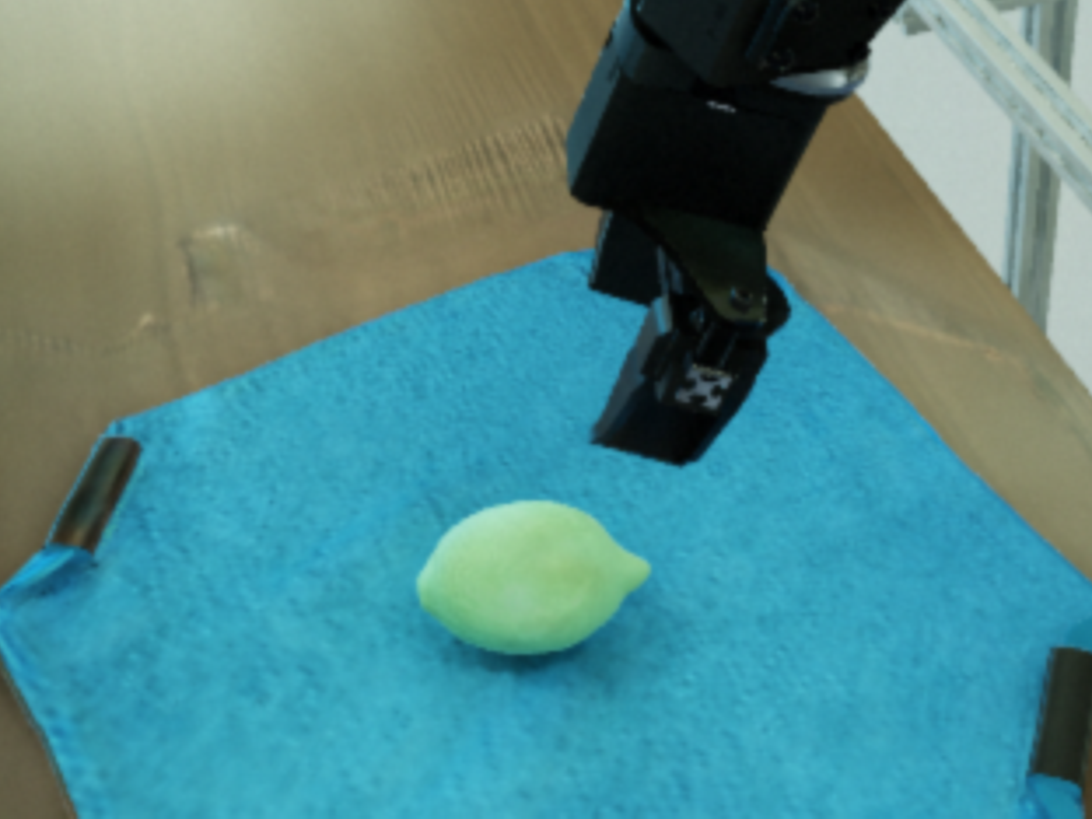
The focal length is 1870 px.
**Question:** Planning a pinch grasp: is the green citrus fruit located at 544,568 narrower than the 12 centimeters finger gap? (Y/N)
**Answer:** Y

**Question:** what is distance of the green citrus fruit located at 544,568 to the camera
Measure in cm.
**Answer:** Maybe 51.9 centimeters.

